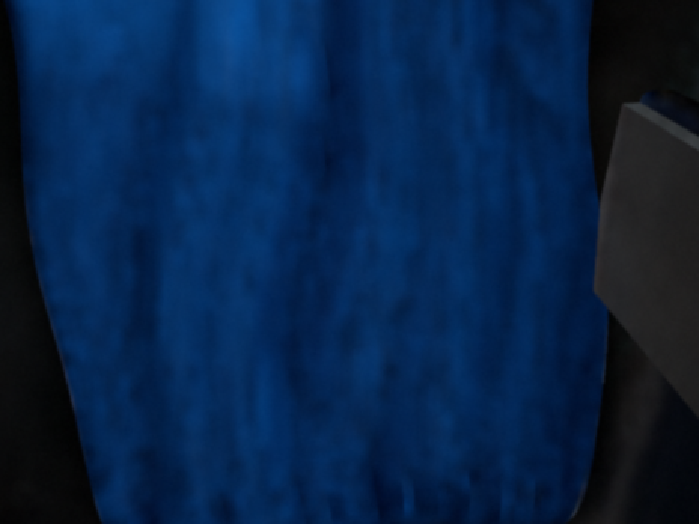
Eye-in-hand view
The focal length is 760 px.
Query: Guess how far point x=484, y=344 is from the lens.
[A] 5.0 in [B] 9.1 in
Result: B
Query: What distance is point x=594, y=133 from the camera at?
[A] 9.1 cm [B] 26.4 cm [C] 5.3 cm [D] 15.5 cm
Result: B
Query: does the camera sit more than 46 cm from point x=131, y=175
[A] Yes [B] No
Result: B
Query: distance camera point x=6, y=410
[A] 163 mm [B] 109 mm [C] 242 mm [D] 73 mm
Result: C
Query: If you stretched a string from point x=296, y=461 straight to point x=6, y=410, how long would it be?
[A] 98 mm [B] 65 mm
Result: A
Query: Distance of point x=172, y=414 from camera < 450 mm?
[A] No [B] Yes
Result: B
